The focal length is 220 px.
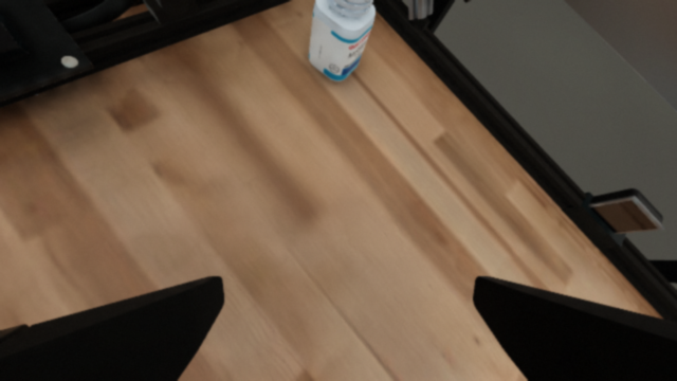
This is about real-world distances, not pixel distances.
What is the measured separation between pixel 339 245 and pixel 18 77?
0.259m

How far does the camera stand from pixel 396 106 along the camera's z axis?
250mm

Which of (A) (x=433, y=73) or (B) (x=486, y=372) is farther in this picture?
(A) (x=433, y=73)

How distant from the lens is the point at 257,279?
17.3 cm

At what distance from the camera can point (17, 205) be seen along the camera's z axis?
153 mm

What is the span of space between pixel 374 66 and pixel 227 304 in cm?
28.2

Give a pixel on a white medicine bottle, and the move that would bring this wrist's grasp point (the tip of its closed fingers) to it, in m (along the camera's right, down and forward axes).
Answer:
(334, 35), offset (-0.007, -0.165, 0.121)

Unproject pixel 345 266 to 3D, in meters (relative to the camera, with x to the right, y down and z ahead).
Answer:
(0.006, 0.066, 0.190)

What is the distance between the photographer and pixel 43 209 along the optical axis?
0.155 metres

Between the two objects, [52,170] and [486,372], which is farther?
[486,372]

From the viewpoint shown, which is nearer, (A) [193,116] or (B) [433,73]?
(A) [193,116]

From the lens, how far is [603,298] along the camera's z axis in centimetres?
24.0

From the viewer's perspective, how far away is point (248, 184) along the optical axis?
0.626 ft

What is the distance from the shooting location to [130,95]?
190 millimetres

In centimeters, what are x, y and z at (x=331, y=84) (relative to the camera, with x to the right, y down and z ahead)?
(-0.8, -11.6, 23.9)

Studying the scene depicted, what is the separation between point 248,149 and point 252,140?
10 mm

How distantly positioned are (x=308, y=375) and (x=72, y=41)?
0.309 m

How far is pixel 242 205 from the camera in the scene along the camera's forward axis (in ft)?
0.607
